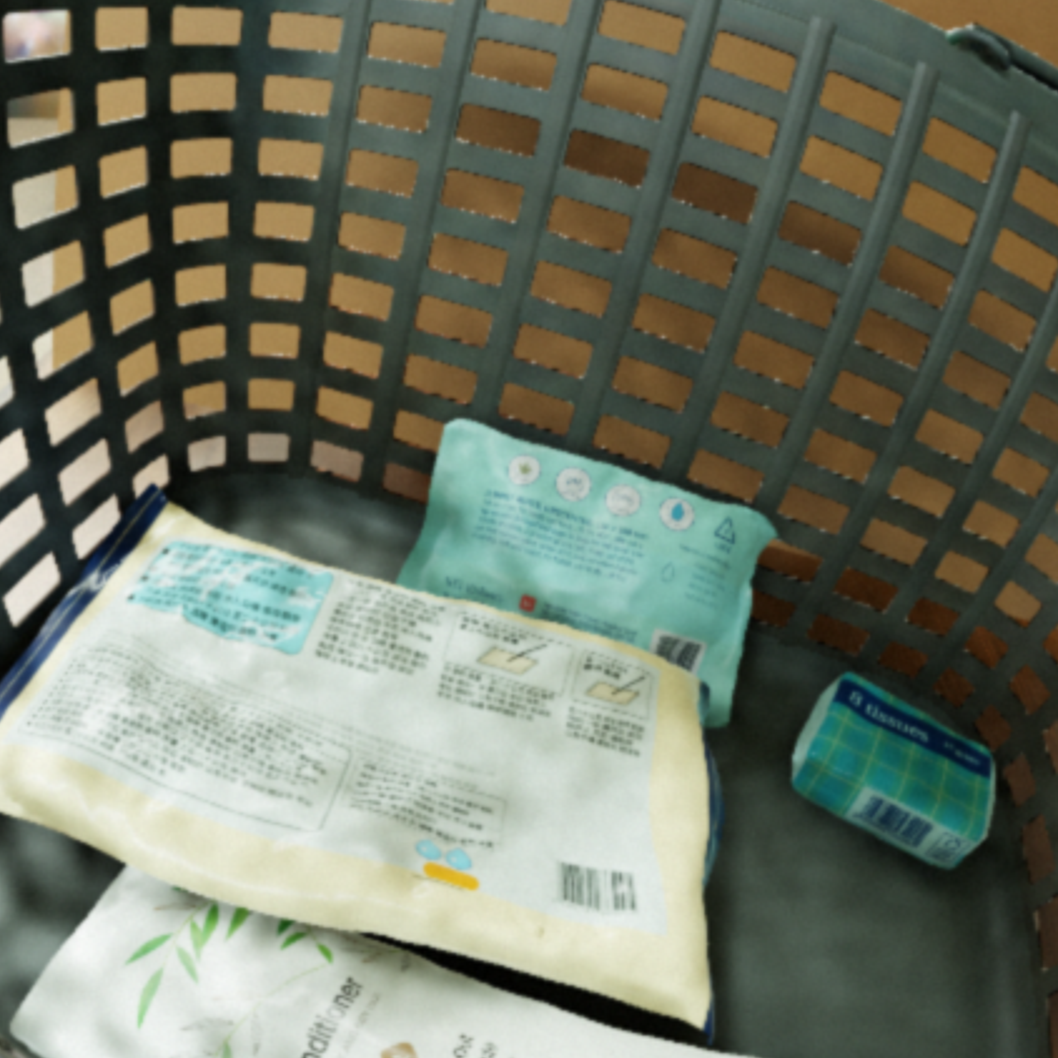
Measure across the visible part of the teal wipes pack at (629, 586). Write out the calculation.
Physical span ~ 12.2 cm
Edges: (423, 522), (746, 623)
Apparent span = sqrt((746 - 423)**2 + (623 - 522)**2) = 338 px
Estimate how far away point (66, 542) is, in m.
0.221
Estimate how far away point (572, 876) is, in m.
0.164
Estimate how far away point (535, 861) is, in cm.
16.5
